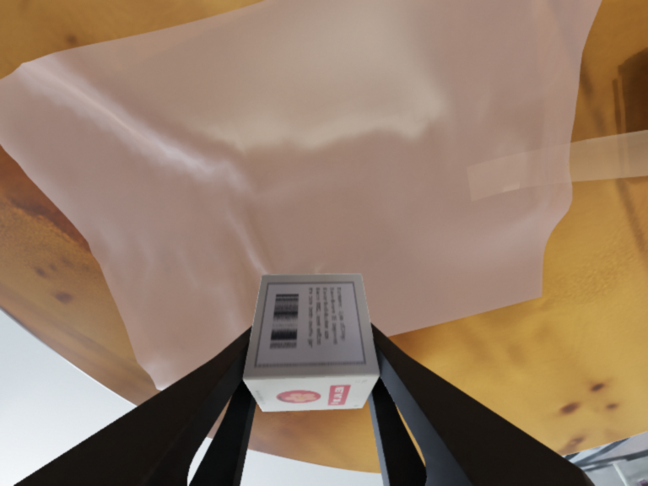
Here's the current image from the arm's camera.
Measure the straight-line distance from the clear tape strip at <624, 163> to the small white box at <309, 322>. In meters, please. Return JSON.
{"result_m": 0.147}
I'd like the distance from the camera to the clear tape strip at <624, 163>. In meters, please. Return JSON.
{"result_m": 0.104}
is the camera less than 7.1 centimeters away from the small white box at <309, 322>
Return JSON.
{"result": false}
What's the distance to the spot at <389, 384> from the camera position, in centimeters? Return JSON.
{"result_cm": 7.2}
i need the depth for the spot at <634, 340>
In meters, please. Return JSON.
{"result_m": 0.177}
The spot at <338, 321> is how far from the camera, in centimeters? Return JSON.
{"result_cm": 9.2}
